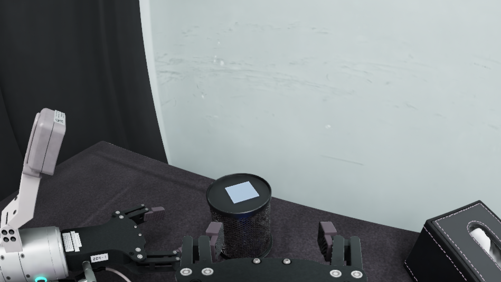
The distance from the fingertips to the black mesh pen holder located at (241, 187) is sixteen centimetres.
Centering the tool tip on the tissue box located at (453, 226) calls for a sideways translation of twenty-three centimetres right.
From the end effector fingertips to the spot at pixel (175, 264) it is fourteen centimetres.
